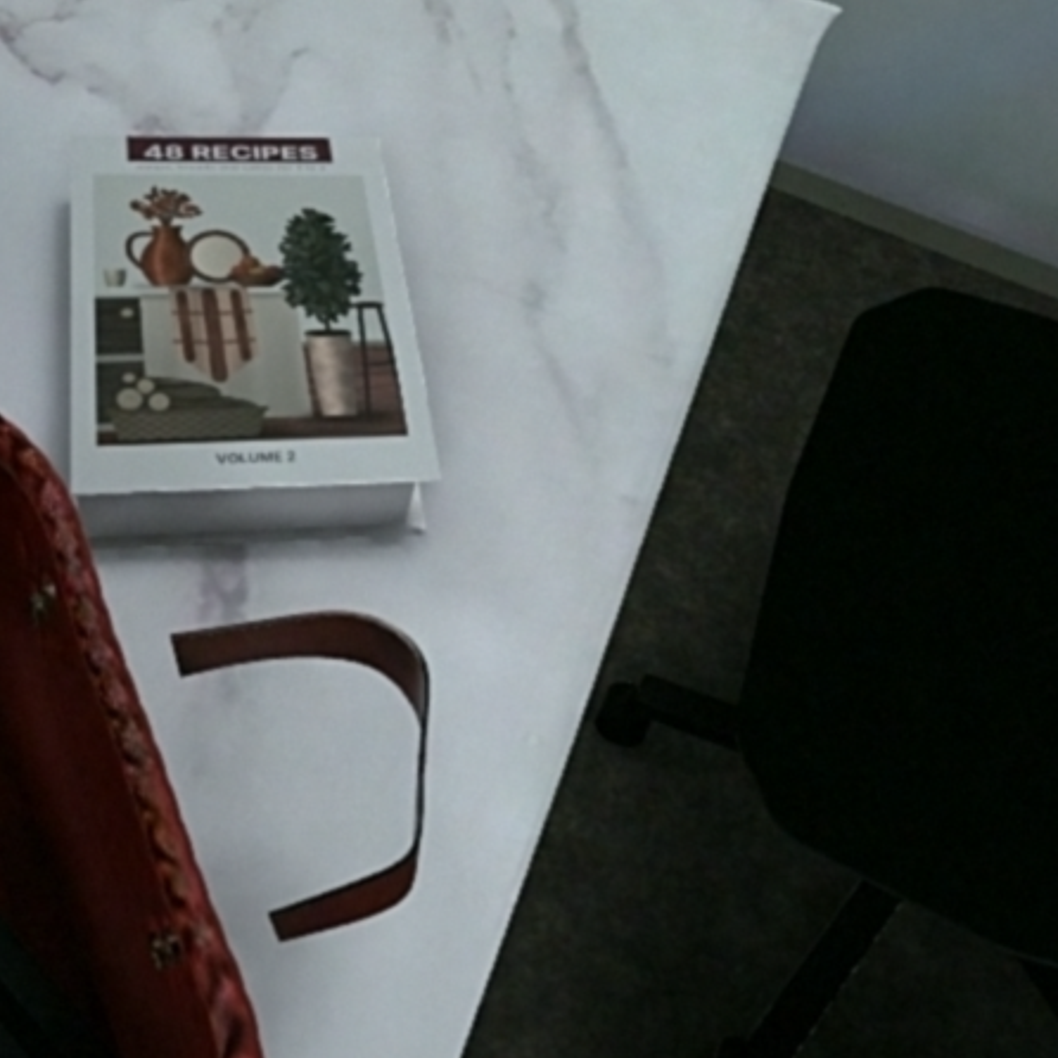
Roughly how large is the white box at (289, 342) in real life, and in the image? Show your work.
Actual size ≈ 15.4 cm
Opposite edges: (71, 342), (417, 342)
Size in the image = 417 - 71 = 346 px
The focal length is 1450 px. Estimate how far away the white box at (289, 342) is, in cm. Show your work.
Distance = focal length · actual size / size in the image = 1450 · 15.4 / 346 = 64.5 cm
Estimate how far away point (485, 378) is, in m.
0.715
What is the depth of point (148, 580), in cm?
61.7
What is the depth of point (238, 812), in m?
0.559
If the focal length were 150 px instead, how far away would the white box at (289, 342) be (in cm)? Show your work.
Distance = focal length · actual size / size in the image = 150 · 15.4 / 346 = 6.7 cm
